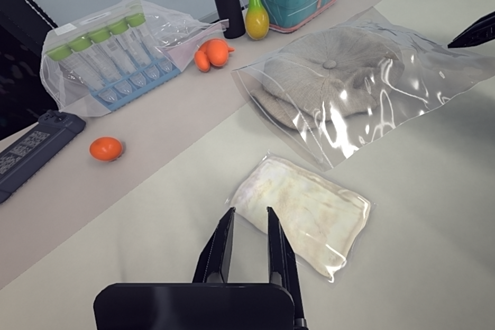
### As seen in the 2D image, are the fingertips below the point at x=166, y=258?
No

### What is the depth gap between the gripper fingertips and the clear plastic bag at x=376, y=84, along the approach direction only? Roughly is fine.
18cm

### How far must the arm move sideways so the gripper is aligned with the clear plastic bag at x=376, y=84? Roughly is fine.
Right 18cm

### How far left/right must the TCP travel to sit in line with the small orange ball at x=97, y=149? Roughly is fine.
Left 26cm

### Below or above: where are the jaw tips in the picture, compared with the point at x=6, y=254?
Above

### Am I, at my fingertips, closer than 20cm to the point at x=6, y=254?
No

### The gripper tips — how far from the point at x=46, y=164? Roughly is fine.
45cm

